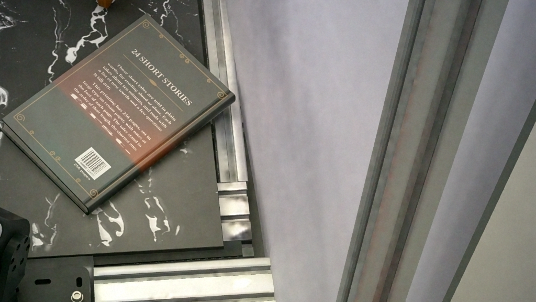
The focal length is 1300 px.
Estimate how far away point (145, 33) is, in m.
1.426
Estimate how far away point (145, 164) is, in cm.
134.7
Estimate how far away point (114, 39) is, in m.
1.418
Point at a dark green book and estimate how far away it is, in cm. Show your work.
Pixel: (148, 90)
Endpoints: (40, 170), (190, 53)
Span in the image = √((190 - 40)² + (170 - 53)²) = 190 px
Physical span ≈ 20.9 cm
Distance from the camera = focal length × physical span / span in the image = 1300 × 20.9 / 190 = 143.0 cm
